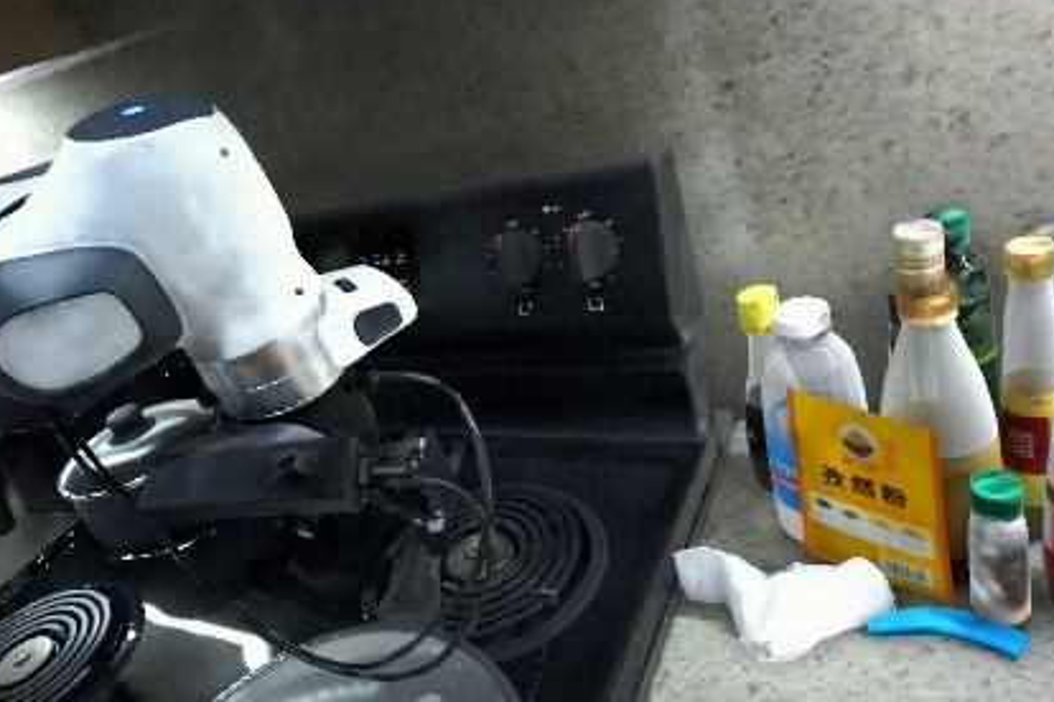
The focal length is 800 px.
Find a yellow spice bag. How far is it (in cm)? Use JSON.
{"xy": [894, 497], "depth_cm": 59.6}
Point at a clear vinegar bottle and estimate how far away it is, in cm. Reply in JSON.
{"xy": [805, 326], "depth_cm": 62.7}
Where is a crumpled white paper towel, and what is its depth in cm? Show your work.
Pixel: (795, 593)
Opposite edges: (778, 660), (785, 567)
Apparent size = sqrt((785 - 778)^2 + (660 - 567)^2) = 93 px
Actual size ≈ 6.9 cm
Depth = focal length * actual size / apparent size = 800 * 6.9 / 93 = 59.4 cm
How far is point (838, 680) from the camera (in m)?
0.585
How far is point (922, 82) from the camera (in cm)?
65.6
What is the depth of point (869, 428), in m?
0.586
